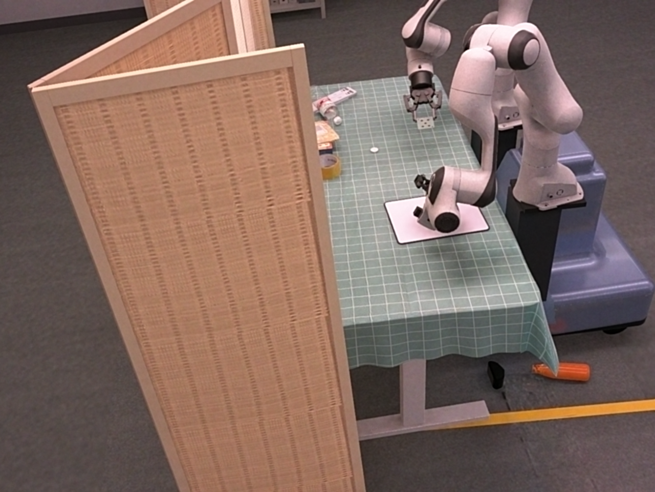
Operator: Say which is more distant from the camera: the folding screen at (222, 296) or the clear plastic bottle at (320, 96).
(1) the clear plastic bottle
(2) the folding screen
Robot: 1
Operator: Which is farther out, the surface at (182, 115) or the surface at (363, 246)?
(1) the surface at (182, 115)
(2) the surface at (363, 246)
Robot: 2
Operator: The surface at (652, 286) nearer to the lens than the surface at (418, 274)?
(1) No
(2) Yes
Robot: 1
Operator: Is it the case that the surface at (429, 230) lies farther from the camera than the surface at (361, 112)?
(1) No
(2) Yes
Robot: 1
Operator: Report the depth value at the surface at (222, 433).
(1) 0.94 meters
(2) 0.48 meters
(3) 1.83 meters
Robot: 3
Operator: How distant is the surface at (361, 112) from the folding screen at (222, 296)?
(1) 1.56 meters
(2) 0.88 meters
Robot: 1
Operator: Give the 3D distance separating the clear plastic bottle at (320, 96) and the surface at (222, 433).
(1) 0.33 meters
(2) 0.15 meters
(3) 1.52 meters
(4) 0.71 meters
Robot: 3
